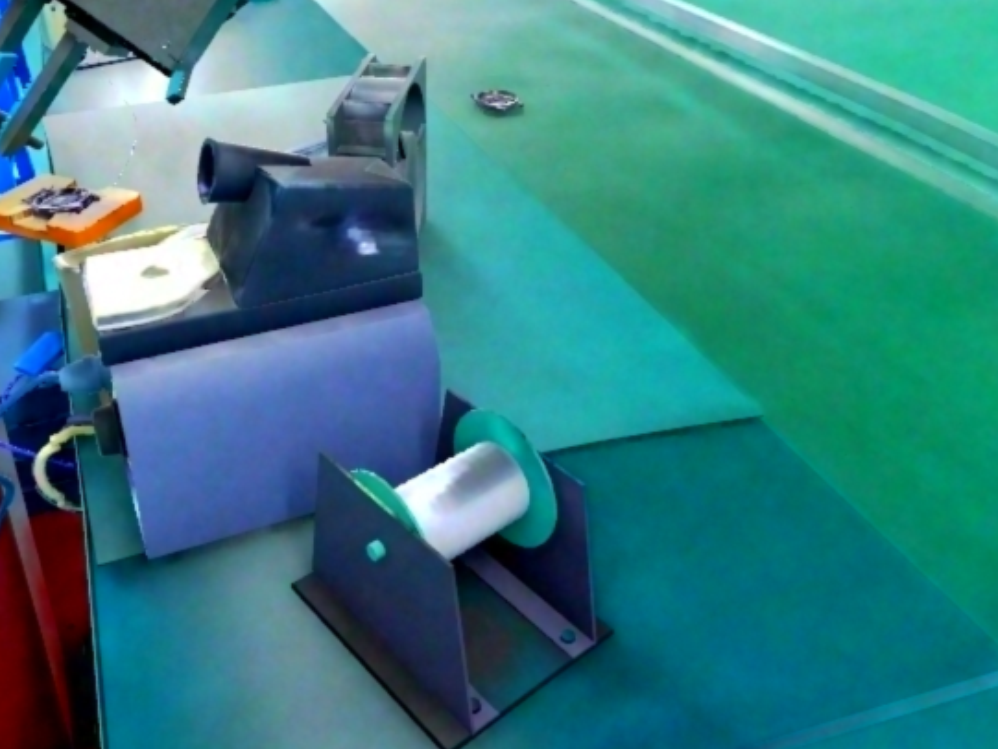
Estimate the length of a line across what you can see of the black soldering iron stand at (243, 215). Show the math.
True size ≈ 8.6 cm
Edge pixels: (227, 142), (268, 331)
Size in the image = √((268 − 227)² + (331 − 142)²) = 193 px
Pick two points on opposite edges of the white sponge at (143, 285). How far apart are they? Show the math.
True size ≈ 5.8 cm
Edge pixels: (89, 295), (221, 273)
Size in the image = √((221 − 89)² + (295 − 273)²) = 134 px
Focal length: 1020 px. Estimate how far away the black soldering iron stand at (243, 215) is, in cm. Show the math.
Depth = focal length × true size ÷ size in the image = 1020 × 8.6 ÷ 193 = 45.5 cm
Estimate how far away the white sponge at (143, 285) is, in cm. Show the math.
Depth = focal length × true size ÷ size in the image = 1020 × 5.8 ÷ 134 = 44.1 cm
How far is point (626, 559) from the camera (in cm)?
47.0
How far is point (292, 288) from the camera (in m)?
0.452
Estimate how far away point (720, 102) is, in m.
1.013
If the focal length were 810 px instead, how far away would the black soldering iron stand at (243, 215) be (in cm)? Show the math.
Depth = focal length × true size ÷ size in the image = 810 × 8.6 ÷ 193 = 36.1 cm
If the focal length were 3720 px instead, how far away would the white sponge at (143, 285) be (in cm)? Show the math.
Depth = focal length × true size ÷ size in the image = 3720 × 5.8 ÷ 134 = 161.0 cm
